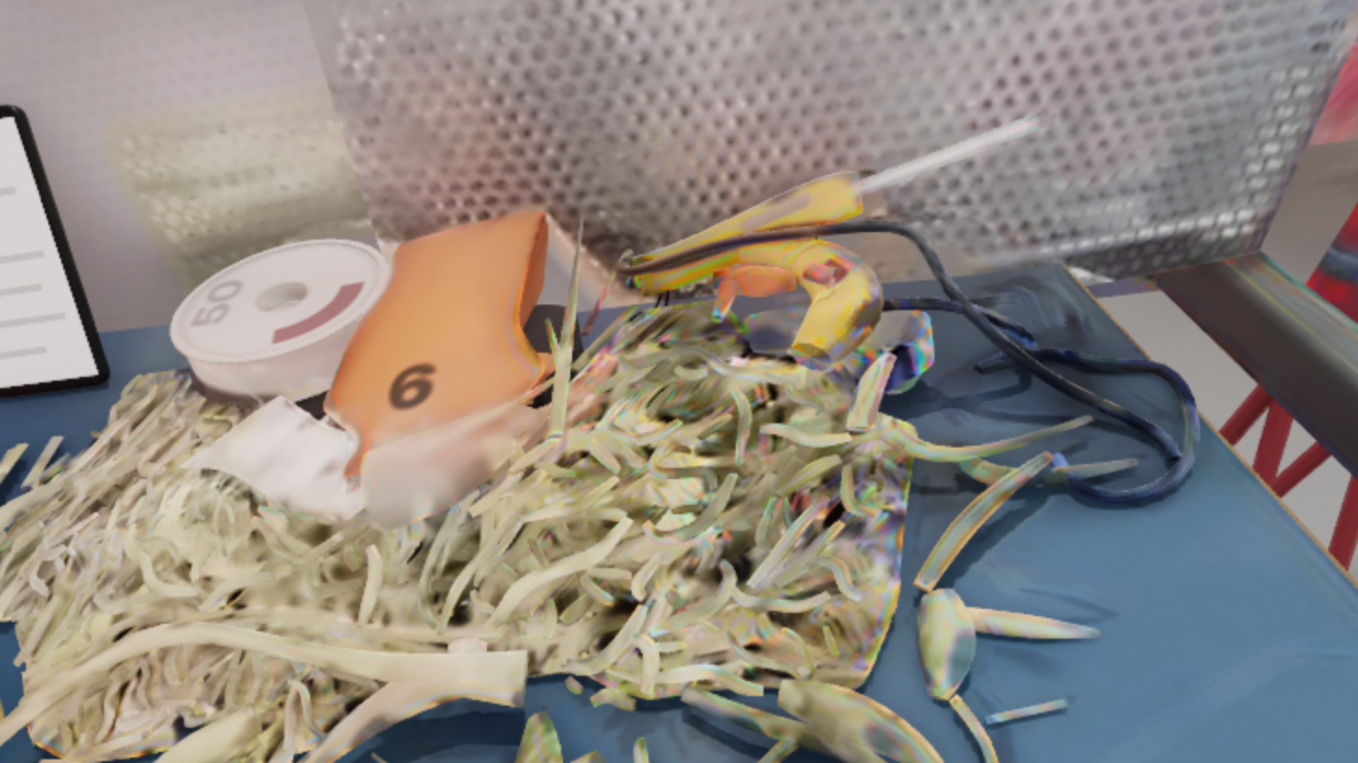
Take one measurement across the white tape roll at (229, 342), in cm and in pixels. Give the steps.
Actual span ≈ 9.1 cm
Edge pixels: (187, 357), (371, 296)
Span in the image = √((371 − 187)² + (357 − 296)²) = 194 px
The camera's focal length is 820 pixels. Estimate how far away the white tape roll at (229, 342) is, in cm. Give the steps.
Distance from the camera = focal length × actual span / span in the image = 820 × 9.1 / 194 = 38.5 cm
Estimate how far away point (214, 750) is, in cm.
27.8
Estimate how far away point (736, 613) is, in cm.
29.6
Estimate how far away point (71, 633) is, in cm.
32.7
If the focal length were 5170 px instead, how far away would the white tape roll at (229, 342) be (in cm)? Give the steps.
Distance from the camera = focal length × actual span / span in the image = 5170 × 9.1 / 194 = 242.5 cm
